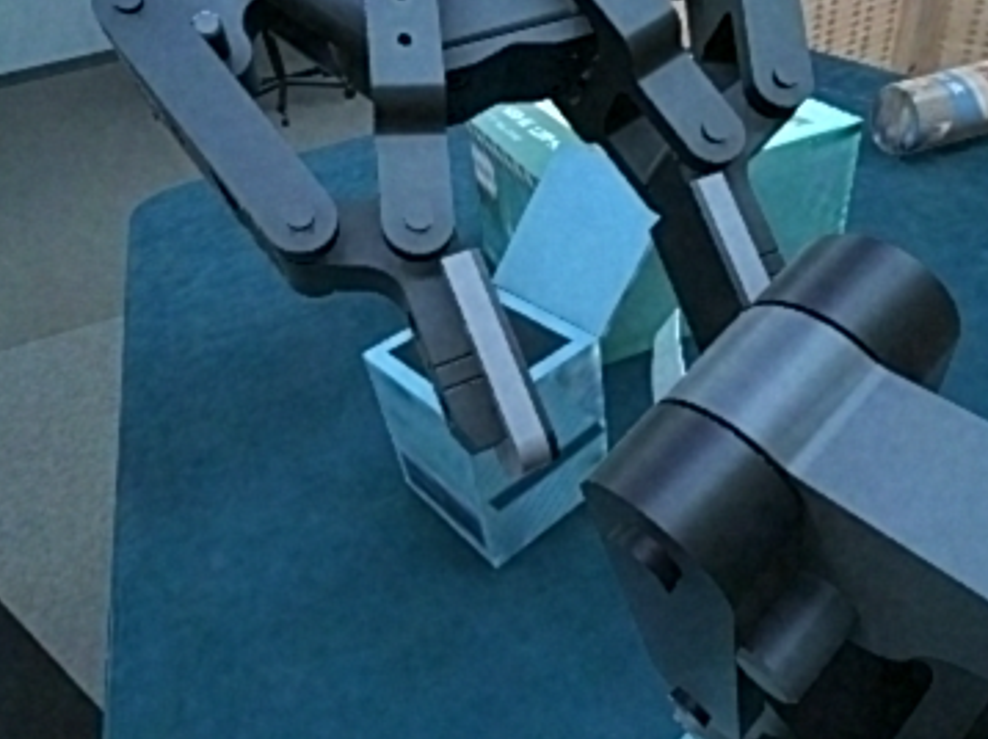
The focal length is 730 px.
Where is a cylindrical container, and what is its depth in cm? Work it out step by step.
Position in the image: (975, 111)
Endpoints: (947, 71), (963, 137)
Size in pixels = sqrt((963 - 947)^2 + (137 - 71)^2) = 68 px
Real size: about 4.8 cm
Distance from the camera = focal length * real size / size in pixels = 730 * 4.8 / 68 = 51.5 cm
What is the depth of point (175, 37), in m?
0.122
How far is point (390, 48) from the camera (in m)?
0.122
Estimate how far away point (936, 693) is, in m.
0.074
